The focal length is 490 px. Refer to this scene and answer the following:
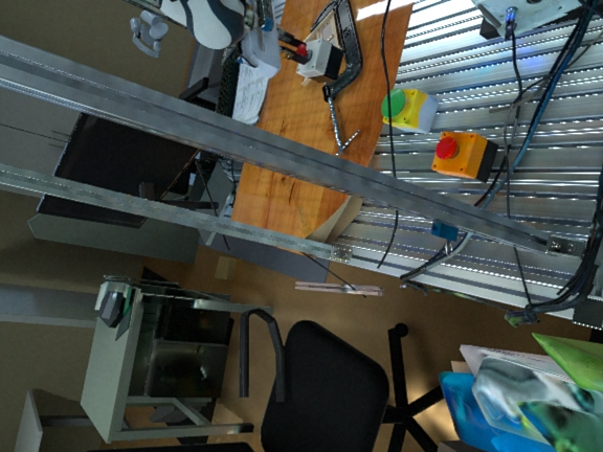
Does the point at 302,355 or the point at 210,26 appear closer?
the point at 210,26

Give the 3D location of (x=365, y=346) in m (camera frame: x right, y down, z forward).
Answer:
(0.264, 0.499, 2.031)

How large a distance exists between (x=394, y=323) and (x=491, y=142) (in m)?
1.208

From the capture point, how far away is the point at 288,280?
8.378ft

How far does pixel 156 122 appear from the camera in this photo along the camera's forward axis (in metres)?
0.388

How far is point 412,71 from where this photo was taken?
3.494 ft

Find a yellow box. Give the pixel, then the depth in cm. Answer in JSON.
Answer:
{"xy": [415, 107], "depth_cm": 95.7}

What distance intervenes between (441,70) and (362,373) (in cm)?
79.8

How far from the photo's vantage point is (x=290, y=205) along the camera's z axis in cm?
133.9

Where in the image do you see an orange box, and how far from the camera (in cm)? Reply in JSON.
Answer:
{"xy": [473, 160], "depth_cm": 83.3}

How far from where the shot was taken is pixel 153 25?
5.629 ft

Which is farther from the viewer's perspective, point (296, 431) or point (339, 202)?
point (296, 431)

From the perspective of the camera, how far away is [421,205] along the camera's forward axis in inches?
22.52

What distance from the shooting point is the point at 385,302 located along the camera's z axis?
6.534 feet

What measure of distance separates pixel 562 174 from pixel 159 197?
1221 mm

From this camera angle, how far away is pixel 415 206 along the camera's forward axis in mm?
566

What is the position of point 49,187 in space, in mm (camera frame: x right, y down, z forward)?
(-402, -61, 759)

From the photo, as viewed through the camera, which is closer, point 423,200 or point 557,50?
point 423,200

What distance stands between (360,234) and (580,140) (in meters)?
0.468
